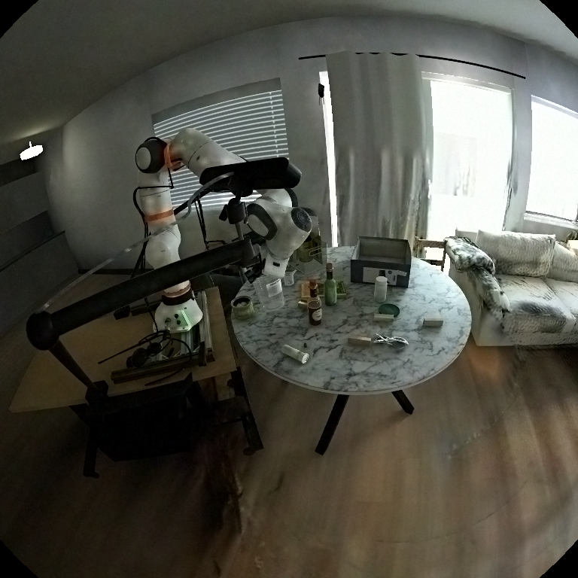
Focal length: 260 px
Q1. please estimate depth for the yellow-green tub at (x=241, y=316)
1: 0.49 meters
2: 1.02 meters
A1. 2: 1.02 meters

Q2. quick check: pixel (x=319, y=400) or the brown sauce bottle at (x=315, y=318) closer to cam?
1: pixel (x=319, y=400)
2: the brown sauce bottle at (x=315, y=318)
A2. 2: the brown sauce bottle at (x=315, y=318)

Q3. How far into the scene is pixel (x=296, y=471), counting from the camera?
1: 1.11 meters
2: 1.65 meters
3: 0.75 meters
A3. 1: 1.11 meters

